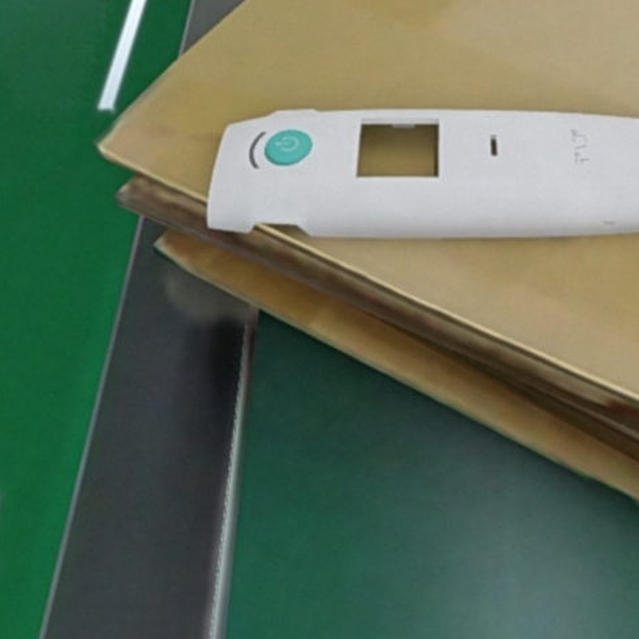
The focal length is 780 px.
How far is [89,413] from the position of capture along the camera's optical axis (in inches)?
9.18

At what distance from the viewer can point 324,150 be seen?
0.614 feet

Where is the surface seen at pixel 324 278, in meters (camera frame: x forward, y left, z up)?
(0.196, -0.002, 0.011)

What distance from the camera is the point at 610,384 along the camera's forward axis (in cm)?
15.7

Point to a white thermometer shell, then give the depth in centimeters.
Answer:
(607, 159), 17.6 centimeters

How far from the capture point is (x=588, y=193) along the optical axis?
173mm

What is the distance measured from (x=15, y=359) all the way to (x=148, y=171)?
7.7cm

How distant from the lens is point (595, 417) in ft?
0.587

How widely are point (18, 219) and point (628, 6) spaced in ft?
0.694

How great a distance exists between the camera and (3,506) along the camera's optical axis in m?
0.222

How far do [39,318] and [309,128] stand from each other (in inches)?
4.39

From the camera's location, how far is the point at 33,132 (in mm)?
301

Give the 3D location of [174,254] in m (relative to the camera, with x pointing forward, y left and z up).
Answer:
(0.246, 0.043, 0.021)

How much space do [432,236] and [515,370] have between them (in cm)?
3.6

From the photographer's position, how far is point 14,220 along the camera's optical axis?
0.911ft
